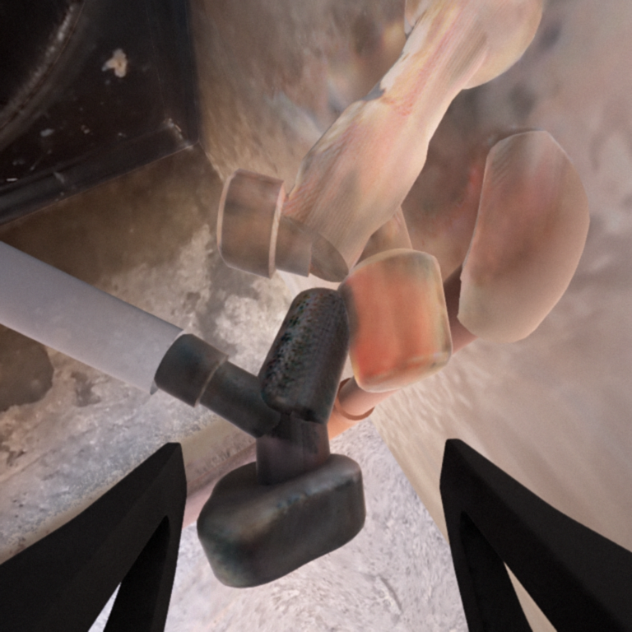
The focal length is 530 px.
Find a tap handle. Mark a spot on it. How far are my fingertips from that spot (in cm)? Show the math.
Where the fingertips would meet: at (313, 462), depth ≈ 11.4 cm
Tap handle: at (306, 508), depth ≈ 10.9 cm
Ahead = object depth - fingertip depth = 10.9 - 11.4 = -0.5 cm
Right of the fingertips ≈ -0.2 cm
Down from the fingertips ≈ 0.8 cm
Straight-line distance = √(ahead² + right² + down²) = √((-0.5)² + (-0.2)² + 0.8²) = 1.0 cm
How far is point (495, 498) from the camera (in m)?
0.084
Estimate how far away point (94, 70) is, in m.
0.375
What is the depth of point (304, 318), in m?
0.129
